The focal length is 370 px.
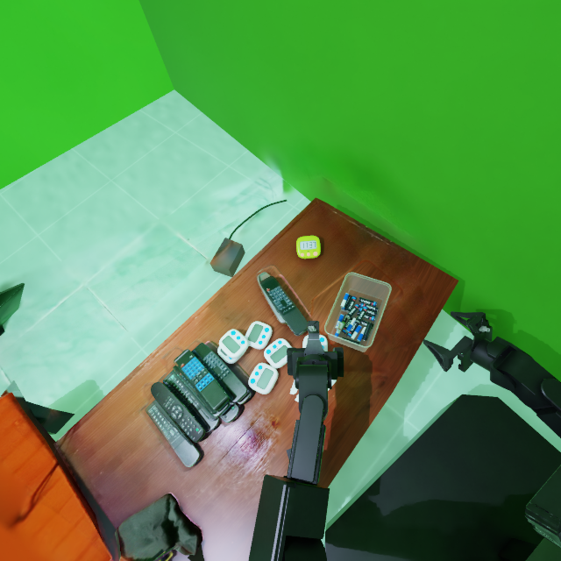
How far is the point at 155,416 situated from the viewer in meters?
0.95

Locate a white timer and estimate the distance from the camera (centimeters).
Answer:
(280, 351), 99.3 centimeters

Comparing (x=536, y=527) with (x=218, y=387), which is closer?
(x=536, y=527)

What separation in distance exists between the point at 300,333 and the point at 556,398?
558mm

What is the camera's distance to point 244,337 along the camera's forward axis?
3.296 feet

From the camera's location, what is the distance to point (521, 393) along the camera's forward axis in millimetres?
732

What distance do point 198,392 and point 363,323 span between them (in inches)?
18.48

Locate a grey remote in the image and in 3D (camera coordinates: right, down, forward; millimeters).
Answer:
[177,434], at (-256, 383, 922)

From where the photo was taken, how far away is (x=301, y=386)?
2.408 feet

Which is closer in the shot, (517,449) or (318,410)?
(318,410)

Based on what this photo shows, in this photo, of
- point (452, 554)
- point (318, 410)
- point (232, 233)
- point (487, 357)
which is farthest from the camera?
point (232, 233)

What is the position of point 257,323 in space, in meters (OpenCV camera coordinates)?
(-0.065, 0.120, 1.042)

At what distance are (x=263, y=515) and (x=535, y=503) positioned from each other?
45.4cm

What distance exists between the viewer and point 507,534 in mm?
820

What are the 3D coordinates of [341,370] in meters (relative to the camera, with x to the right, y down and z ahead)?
(0.141, 0.208, 0.857)

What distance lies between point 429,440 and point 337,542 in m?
0.32

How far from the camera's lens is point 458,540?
2.708 ft

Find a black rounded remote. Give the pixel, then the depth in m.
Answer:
(177,410), 0.930 m

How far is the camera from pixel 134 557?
0.80 m

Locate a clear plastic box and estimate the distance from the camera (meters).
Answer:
[350,282], 1.055 meters

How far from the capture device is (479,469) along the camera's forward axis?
886 millimetres
